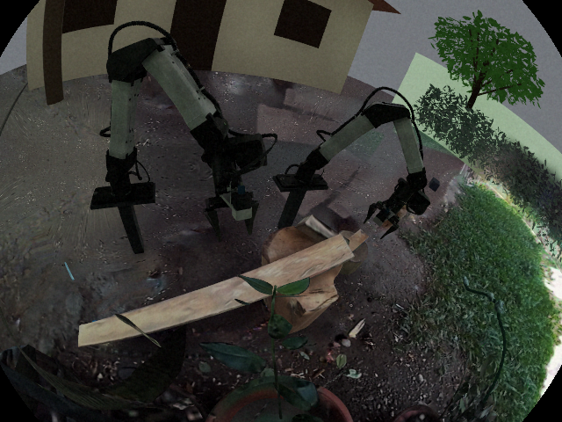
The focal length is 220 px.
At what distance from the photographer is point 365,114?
0.570 metres

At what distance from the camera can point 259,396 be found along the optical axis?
0.883 ft

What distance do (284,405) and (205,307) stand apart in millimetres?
284

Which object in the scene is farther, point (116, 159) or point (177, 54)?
point (116, 159)

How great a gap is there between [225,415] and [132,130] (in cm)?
59.2

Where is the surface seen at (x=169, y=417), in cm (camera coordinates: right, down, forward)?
(-21.7, 40.3, 25.6)

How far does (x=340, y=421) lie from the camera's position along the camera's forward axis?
223mm

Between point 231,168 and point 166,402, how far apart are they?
0.527m

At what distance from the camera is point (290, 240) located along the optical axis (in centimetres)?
60.2

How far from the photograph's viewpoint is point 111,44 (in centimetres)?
25.5

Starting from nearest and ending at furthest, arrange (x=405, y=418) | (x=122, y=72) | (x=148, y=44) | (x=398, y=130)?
(x=148, y=44), (x=122, y=72), (x=405, y=418), (x=398, y=130)

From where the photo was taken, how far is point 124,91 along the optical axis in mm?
325

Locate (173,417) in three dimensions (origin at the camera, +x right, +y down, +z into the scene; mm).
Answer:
(-210, 403, 259)

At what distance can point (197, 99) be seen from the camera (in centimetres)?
36.3

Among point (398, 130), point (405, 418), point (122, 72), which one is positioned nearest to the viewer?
point (122, 72)

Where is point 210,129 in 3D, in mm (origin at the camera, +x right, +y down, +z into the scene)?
(-139, -160, 399)

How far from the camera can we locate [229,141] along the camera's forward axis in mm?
458

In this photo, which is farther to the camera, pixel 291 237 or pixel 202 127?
pixel 291 237

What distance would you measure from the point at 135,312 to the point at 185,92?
543mm

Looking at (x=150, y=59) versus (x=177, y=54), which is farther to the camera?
(x=177, y=54)

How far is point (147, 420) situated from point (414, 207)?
3.076 feet

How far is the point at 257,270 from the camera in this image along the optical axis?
507 millimetres

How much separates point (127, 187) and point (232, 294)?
0.409 meters
